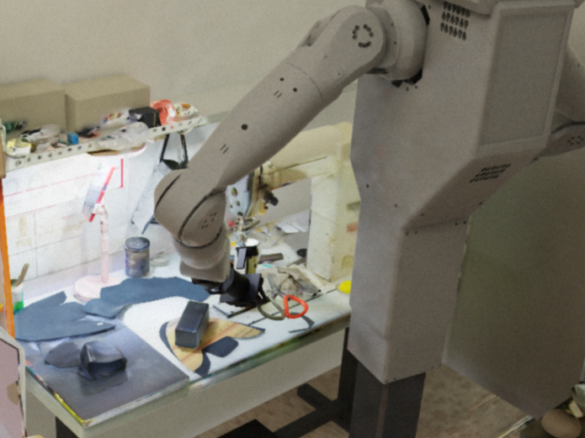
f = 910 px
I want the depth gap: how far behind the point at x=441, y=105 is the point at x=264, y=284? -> Around 0.74 metres
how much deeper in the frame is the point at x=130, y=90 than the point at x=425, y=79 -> Around 0.44 metres
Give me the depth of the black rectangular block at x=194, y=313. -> Around 2.18 metres
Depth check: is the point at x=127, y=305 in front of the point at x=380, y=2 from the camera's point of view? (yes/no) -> No
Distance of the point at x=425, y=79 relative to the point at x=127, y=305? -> Around 1.00 metres
